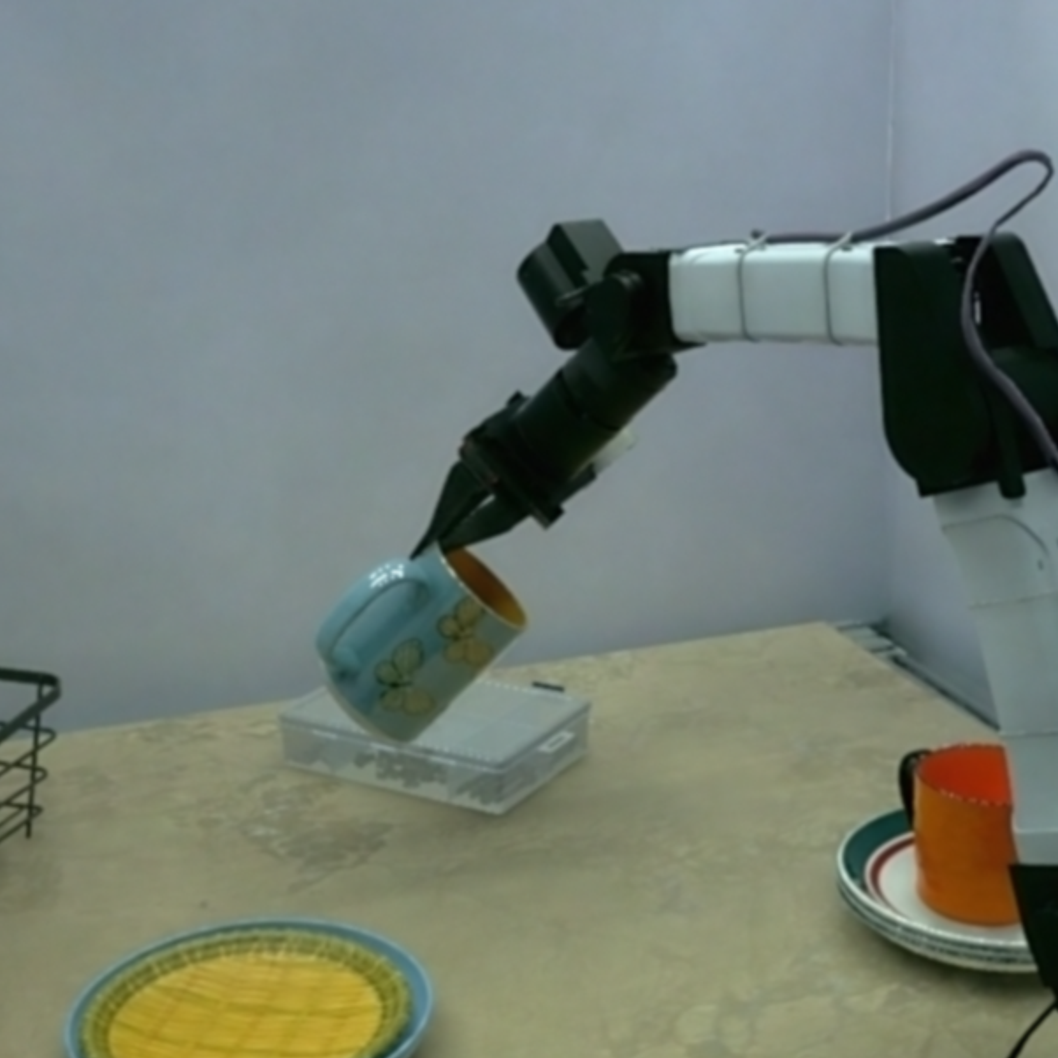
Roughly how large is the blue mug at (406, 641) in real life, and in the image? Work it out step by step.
Actual size ≈ 13.9 cm
Edge pixels: (341, 707), (483, 564)
Apparent size = √((483 − 341)² + (707 − 564)²) = 202 px
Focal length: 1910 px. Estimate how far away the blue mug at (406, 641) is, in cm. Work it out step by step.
Distance = focal length × actual size / apparent size = 1910 × 13.9 / 202 = 131.4 cm
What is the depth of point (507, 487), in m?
1.22
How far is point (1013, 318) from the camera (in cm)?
101.2
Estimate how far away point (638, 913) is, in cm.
121.9
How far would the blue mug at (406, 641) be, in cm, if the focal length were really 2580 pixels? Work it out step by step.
Distance = focal length × actual size / apparent size = 2580 × 13.9 / 202 = 177.5 cm
